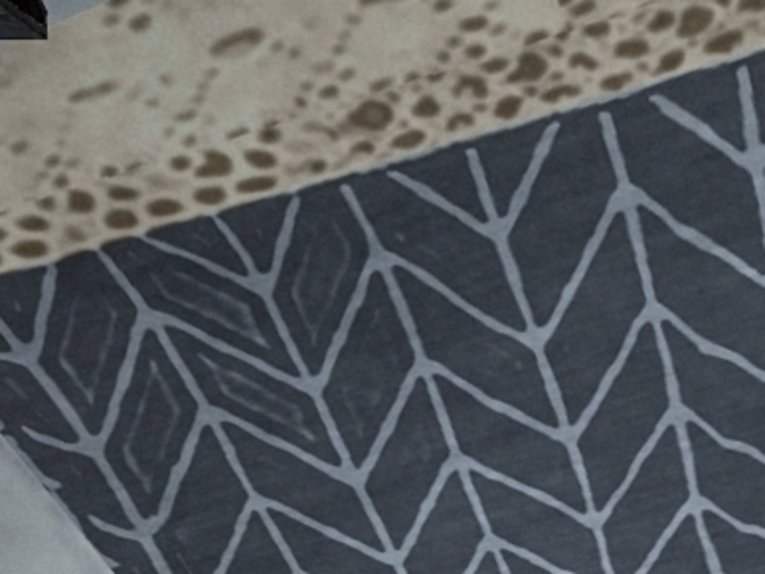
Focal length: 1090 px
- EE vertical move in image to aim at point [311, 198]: Up
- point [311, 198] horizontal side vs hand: Right
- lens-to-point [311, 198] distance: 229 millimetres
